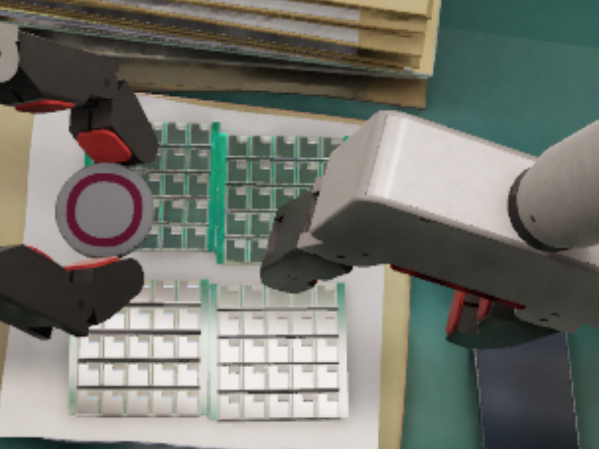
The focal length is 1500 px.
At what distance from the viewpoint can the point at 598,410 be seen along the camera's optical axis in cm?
113.8

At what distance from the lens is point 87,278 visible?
3.140ft

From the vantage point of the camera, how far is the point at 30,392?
112.1cm

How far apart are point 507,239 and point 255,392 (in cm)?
47.7

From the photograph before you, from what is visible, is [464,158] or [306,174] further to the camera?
[306,174]

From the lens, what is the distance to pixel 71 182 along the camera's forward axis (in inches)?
39.63

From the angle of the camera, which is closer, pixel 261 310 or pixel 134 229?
pixel 134 229

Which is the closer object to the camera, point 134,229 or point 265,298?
point 134,229

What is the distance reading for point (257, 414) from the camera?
43.95 inches

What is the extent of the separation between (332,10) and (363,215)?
378 mm

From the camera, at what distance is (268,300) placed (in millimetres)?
1137

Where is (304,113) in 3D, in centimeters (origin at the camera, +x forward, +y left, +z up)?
(118.0, -0.4, 8.8)

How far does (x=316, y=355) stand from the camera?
3.705 ft

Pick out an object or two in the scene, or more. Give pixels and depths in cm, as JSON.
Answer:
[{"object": "circuit board panel", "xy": [186, 388], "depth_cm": 112.4}, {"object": "white paper sheet", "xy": [44, 410], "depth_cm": 111.8}]

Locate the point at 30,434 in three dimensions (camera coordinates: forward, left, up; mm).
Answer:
(1114, 199, -155)

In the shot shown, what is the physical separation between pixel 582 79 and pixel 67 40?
1.345 ft

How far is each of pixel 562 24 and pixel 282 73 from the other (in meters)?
0.232

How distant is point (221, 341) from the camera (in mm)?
1128
